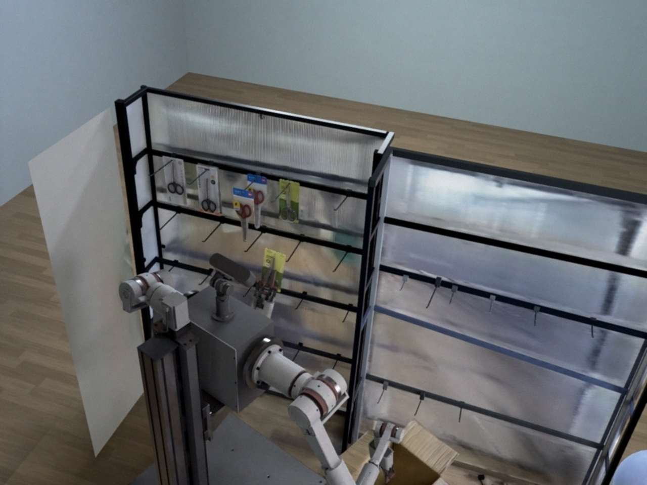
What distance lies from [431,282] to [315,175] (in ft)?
2.012

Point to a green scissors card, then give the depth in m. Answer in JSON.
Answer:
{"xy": [288, 200], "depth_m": 2.659}

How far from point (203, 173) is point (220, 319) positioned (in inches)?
32.11

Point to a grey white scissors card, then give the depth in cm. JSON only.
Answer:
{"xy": [176, 187], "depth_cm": 278.8}

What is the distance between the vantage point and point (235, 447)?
8.684 ft

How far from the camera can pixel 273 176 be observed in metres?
2.641

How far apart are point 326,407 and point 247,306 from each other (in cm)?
41.0

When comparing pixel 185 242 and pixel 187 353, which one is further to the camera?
pixel 185 242

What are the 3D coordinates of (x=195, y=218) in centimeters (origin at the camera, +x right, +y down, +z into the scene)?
(-56.2, -10.5, 297.2)

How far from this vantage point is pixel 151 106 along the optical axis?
272.3cm

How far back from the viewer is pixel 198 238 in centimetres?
302.9

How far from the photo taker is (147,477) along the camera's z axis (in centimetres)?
252.0

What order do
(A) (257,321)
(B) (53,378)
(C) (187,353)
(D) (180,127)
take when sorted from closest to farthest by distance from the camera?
1. (C) (187,353)
2. (A) (257,321)
3. (D) (180,127)
4. (B) (53,378)

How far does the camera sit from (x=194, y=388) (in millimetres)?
1964

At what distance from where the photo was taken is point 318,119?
250.2cm

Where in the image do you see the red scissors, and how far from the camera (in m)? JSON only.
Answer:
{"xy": [242, 204], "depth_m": 2.566}

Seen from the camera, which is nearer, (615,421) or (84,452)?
(615,421)

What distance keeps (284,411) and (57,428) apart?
1.069 metres

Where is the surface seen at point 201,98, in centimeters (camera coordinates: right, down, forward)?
(-46.9, -55.7, 261.3)

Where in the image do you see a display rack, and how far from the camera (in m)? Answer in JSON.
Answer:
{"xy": [613, 437], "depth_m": 2.597}

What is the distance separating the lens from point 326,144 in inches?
100.96
